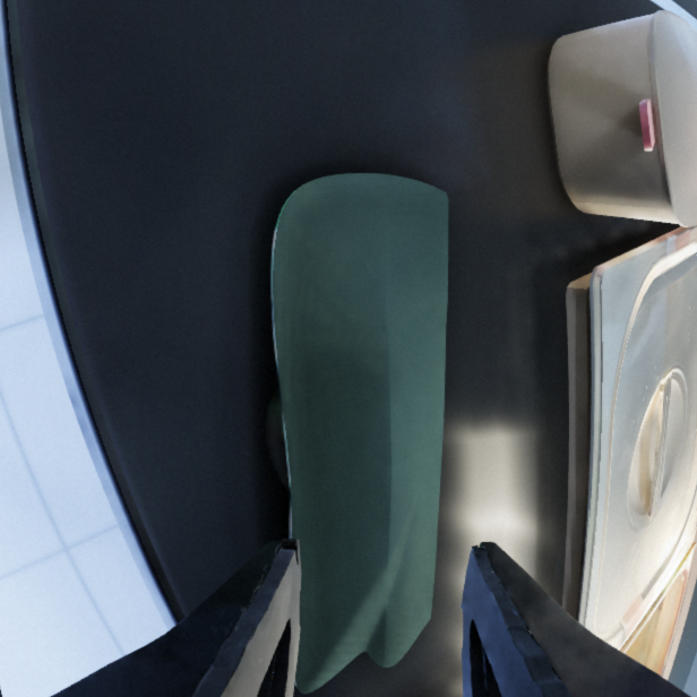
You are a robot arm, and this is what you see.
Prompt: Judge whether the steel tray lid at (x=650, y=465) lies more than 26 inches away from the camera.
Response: no

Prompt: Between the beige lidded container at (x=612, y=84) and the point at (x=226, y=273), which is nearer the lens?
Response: the point at (x=226, y=273)

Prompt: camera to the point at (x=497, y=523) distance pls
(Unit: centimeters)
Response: 26.5 centimeters

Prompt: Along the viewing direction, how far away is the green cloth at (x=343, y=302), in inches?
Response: 6.8 inches

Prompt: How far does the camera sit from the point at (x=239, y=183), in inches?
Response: 6.1 inches

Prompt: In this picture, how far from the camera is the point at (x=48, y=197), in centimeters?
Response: 12.1 centimeters

